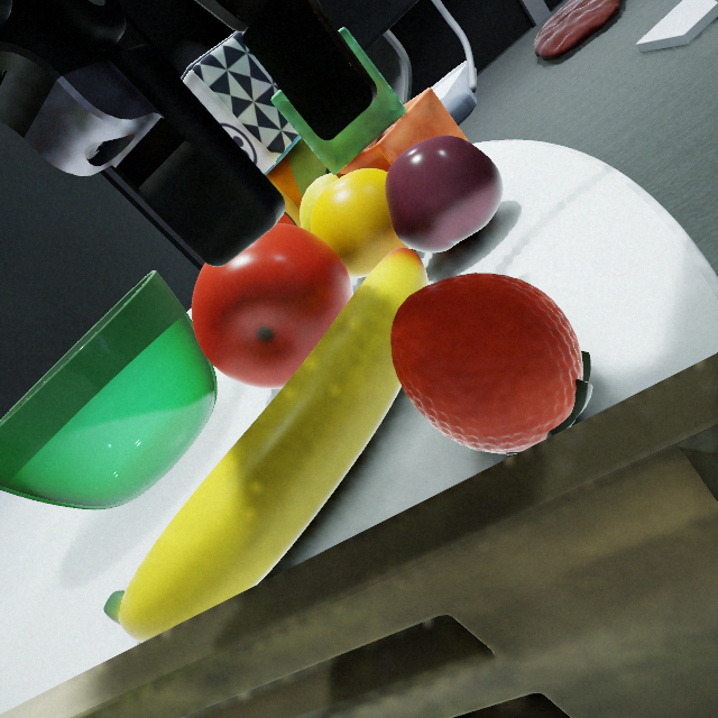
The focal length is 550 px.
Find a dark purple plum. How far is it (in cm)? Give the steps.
Pixel: (445, 190)
Edges: (391, 222), (491, 159)
Size in the image = sqrt((491 - 391)^2 + (222 - 159)^2) = 118 px
Physical size ≈ 5.0 cm
Depth = focal length * physical size / size in the image = 550 * 5.0 / 118 = 23.3 cm
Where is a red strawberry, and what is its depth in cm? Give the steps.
Pixel: (471, 364)
Edges: (410, 401), (568, 320)
Size in the image = sqrt((568 - 410)^2 + (401 - 320)^2) = 178 px
Physical size ≈ 4.0 cm
Depth = focal length * physical size / size in the image = 550 * 4.0 / 178 = 12.4 cm
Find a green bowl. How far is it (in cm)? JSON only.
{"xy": [109, 406], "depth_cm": 26.8}
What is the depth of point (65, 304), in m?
1.570
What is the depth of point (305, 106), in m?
0.167
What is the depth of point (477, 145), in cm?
37.2
